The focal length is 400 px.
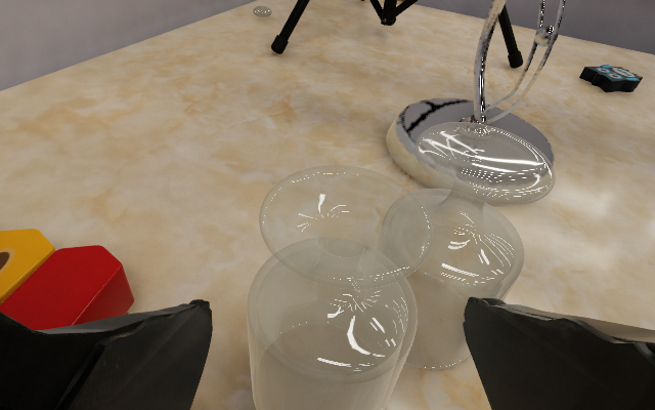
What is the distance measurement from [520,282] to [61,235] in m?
0.302

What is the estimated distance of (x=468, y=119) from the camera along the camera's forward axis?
365mm

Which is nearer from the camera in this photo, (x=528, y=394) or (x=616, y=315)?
(x=528, y=394)

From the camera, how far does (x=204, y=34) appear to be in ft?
1.846

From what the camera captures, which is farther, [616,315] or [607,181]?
[607,181]

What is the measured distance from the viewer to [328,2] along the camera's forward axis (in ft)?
2.458

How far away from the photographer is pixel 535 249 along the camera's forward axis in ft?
0.946

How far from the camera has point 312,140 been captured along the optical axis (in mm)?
374

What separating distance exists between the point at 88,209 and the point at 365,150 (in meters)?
0.229

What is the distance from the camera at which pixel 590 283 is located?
26.8 centimetres

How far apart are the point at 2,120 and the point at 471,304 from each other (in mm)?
418

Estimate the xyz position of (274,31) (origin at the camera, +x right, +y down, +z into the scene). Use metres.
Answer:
(-0.079, -0.261, 0.599)

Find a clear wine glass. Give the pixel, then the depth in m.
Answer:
(345, 283), 0.108 m

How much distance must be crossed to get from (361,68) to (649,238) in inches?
14.08

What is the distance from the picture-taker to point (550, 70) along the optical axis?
0.577 meters

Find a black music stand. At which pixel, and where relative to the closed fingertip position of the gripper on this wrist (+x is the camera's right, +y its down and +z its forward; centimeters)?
(506, 31), offset (23.6, -26.3, 41.4)

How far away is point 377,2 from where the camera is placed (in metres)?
0.597

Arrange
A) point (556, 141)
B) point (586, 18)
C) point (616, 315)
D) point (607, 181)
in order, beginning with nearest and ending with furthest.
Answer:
point (616, 315) < point (607, 181) < point (556, 141) < point (586, 18)

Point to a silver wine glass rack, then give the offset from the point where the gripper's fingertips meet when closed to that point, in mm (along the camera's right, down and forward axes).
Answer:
[544,35], offset (140, -142, 141)

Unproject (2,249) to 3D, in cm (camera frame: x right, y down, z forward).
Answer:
(-16.8, 2.3, 20.6)
